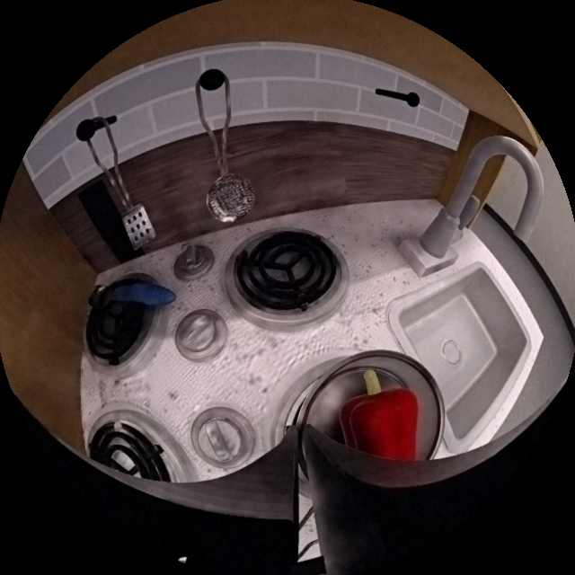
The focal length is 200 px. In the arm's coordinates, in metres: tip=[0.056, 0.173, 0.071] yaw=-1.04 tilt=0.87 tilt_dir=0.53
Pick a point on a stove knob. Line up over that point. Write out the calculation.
Stove knob: at (200, 336)
Where the gripper would land: (296, 425)
Gap right in the picture: about -0.082 m
Gap up in the picture: about 0.069 m
Picture right, in the arm's axes = (cos(yaw), sin(yaw)) = (cos(-1.04), sin(-1.04)) = (0.506, -0.862)
Picture up, in the arm's axes = (-sin(yaw), cos(yaw)) = (0.862, 0.506)
Move = gap right * picture right + gap up * picture up = -0.082 * (0.506, -0.862) + 0.069 * (0.862, 0.506) = (0.018, 0.106) m
Target = tip + move = (0.056, 0.173) + (0.018, 0.106) = (0.074, 0.279) m
Length of the move = sqrt(0.018^2 + 0.106^2) = 0.108 m
Already lined up (within 0.02 m)? 0.108 >= 0.02, so no
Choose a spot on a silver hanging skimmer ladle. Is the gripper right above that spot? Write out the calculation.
Silver hanging skimmer ladle: at (225, 176)
Where the gripper would land: (296, 425)
Gap right in the picture: about -0.061 m
Gap up in the picture: about 0.179 m
Picture right, in the arm's axes = (cos(yaw), sin(yaw)) = (cos(-1.04), sin(-1.04)) = (0.506, -0.862)
Picture up, in the arm's axes = (-sin(yaw), cos(yaw)) = (0.862, 0.506)
Move = gap right * picture right + gap up * picture up = -0.061 * (0.506, -0.862) + 0.179 * (0.862, 0.506) = (0.123, 0.143) m
Target = tip + move = (0.056, 0.173) + (0.123, 0.143) = (0.179, 0.316) m
Length of the move = sqrt(0.123^2 + 0.143^2) = 0.189 m
Lined up (within 0.02 m)? 0.189 >= 0.02, so no
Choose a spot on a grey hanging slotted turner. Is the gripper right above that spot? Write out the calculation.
Grey hanging slotted turner: at (139, 243)
Where the gripper would land: (296, 425)
Gap right in the picture: about -0.161 m
Gap up in the picture: about 0.148 m
Picture right, in the arm's axes = (cos(yaw), sin(yaw)) = (cos(-1.04), sin(-1.04)) = (0.506, -0.862)
Picture up, in the arm's axes = (-sin(yaw), cos(yaw)) = (0.862, 0.506)
Move = gap right * picture right + gap up * picture up = -0.161 * (0.506, -0.862) + 0.148 * (0.862, 0.506) = (0.046, 0.214) m
Target = tip + move = (0.056, 0.173) + (0.046, 0.214) = (0.102, 0.387) m
Length of the move = sqrt(0.046^2 + 0.214^2) = 0.219 m
Lined up (within 0.02 m)? 0.219 >= 0.02, so no
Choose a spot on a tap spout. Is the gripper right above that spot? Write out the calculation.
Tap spout: at (464, 188)
Where the gripper would land: (296, 425)
Gap right in the picture: about 0.184 m
Gap up in the picture: about 0.176 m
Picture right, in the arm's axes = (cos(yaw), sin(yaw)) = (cos(-1.04), sin(-1.04)) = (0.506, -0.862)
Picture up, in the arm's axes = (-sin(yaw), cos(yaw)) = (0.862, 0.506)
Move = gap right * picture right + gap up * picture up = 0.184 * (0.506, -0.862) + 0.176 * (0.862, 0.506) = (0.245, -0.070) m
Target = tip + move = (0.056, 0.173) + (0.245, -0.070) = (0.301, 0.103) m
Length of the move = sqrt(0.245^2 + (-0.070)^2) = 0.255 m
Lined up (within 0.02 m)? 0.255 >= 0.02, so no
